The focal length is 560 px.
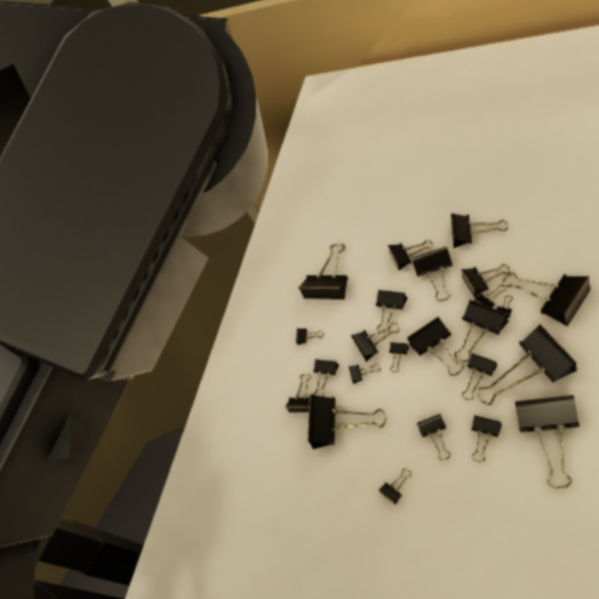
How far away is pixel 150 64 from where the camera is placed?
25.5 cm

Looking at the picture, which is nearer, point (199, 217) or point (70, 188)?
point (70, 188)

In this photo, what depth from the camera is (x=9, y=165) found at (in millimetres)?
253

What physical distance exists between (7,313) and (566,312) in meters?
0.479

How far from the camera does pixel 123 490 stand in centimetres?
131.6

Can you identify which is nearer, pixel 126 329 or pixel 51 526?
pixel 126 329

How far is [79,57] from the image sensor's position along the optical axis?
0.255 metres

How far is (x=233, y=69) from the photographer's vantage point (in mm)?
275

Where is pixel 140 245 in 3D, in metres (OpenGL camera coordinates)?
(-0.069, 0.023, -0.250)

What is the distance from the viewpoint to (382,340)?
24.13 inches

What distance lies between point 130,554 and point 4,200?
80.6 centimetres

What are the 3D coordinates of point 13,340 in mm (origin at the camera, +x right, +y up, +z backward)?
(-123, -18, -249)

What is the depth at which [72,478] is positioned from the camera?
31.5cm

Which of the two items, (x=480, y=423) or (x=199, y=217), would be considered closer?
(x=199, y=217)

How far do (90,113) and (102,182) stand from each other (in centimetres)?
3.1

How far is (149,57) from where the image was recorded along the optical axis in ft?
0.837

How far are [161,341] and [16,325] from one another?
9.0 centimetres
